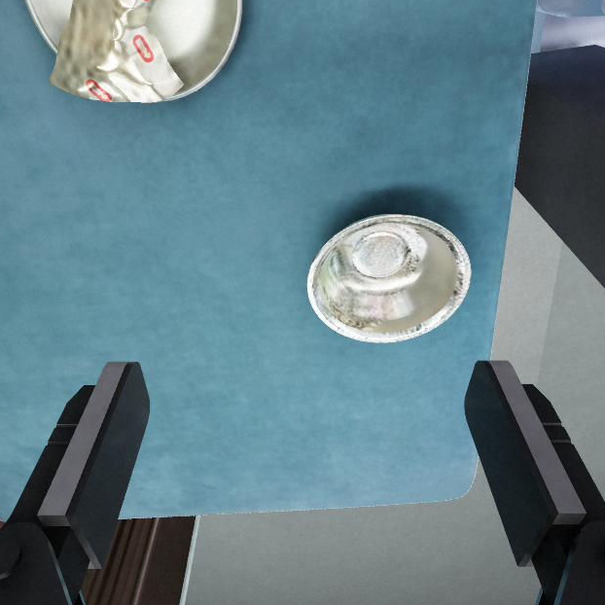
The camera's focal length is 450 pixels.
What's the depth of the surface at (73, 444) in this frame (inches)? 3.8 in.
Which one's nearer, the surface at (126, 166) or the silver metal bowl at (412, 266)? The surface at (126, 166).
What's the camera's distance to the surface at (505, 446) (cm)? 10.5 cm.
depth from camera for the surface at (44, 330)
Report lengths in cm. 46.1 cm.
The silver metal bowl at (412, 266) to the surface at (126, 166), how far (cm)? 25.7 cm.
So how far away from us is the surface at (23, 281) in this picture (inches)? 16.5 in.
